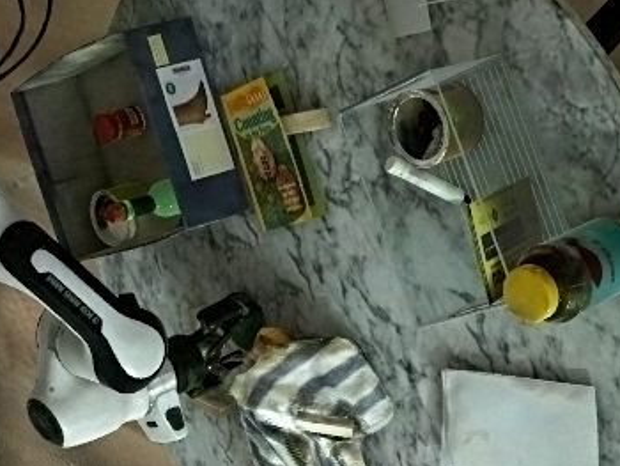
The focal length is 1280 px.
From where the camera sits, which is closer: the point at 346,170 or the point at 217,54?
the point at 346,170

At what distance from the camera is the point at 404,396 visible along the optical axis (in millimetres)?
1620

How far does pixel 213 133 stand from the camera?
171.5 cm

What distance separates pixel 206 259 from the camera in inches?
72.34

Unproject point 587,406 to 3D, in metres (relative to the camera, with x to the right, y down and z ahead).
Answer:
(0.306, 0.191, 1.405)

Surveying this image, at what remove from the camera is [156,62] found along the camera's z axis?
5.489 feet

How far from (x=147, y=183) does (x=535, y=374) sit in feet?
2.28

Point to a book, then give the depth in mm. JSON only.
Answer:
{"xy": [286, 163], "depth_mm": 1632}

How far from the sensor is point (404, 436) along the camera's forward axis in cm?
164.0

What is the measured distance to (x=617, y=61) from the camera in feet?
7.01

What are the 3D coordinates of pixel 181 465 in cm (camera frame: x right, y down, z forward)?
(-20.2, 36.6, 201.7)

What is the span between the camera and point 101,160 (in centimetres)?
195.1

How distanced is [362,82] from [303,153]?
0.14 m

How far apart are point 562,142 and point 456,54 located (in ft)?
0.54

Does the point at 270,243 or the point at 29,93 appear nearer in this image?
the point at 270,243

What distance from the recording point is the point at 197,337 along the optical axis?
168.7cm

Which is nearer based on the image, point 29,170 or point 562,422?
point 562,422

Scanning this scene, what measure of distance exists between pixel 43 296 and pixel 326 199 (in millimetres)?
396
